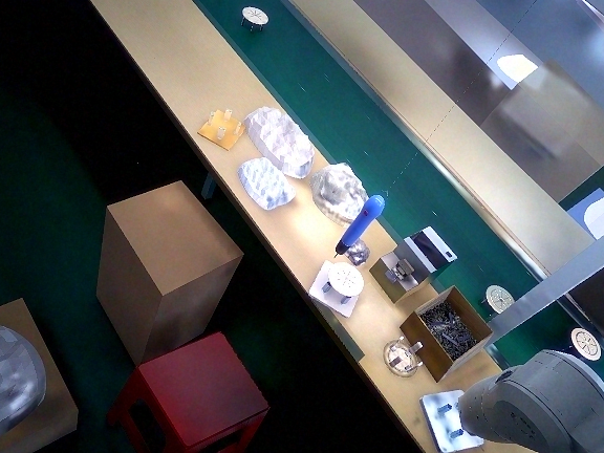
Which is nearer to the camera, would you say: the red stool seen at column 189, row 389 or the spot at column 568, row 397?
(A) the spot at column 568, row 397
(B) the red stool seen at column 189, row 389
A
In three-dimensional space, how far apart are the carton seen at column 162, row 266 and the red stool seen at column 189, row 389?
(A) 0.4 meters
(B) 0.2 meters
A
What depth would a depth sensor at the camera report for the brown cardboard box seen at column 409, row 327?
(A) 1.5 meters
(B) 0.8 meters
A
